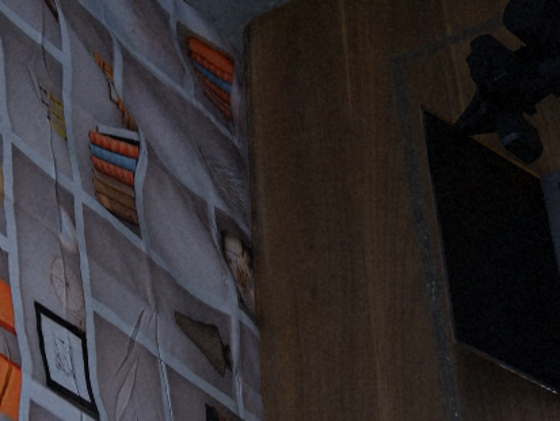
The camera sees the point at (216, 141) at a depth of 2.24 m.
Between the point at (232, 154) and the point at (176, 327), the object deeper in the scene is the point at (232, 154).
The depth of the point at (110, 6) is 2.09 m.
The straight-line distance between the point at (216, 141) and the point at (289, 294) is 0.29 m.
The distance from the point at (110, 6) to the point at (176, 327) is 0.51 m.
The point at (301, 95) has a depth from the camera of 2.31 m.
